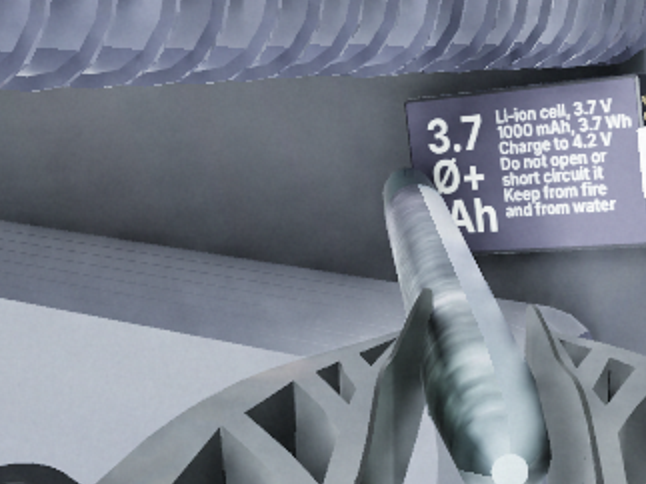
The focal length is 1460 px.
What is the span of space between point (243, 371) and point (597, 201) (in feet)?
0.24

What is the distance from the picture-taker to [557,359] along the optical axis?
0.14 meters

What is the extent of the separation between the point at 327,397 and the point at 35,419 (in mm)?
168

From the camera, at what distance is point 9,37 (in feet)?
0.47

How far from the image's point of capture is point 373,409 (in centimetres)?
11.8

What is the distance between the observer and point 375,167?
12.11 inches

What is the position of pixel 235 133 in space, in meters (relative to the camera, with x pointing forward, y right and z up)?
(0.328, -0.020, 0.024)

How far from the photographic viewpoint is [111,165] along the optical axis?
351 mm

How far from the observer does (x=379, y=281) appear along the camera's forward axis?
12.07 inches

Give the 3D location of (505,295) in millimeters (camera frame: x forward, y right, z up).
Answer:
(293, 37, -11)

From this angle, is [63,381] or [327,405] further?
[63,381]

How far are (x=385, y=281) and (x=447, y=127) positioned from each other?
3.8cm

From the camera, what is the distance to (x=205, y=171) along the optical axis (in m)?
0.33

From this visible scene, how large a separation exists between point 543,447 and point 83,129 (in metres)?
0.25

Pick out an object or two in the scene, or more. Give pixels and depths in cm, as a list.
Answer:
- phone battery (571, 171): 27.4 cm

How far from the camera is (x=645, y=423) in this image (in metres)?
0.12
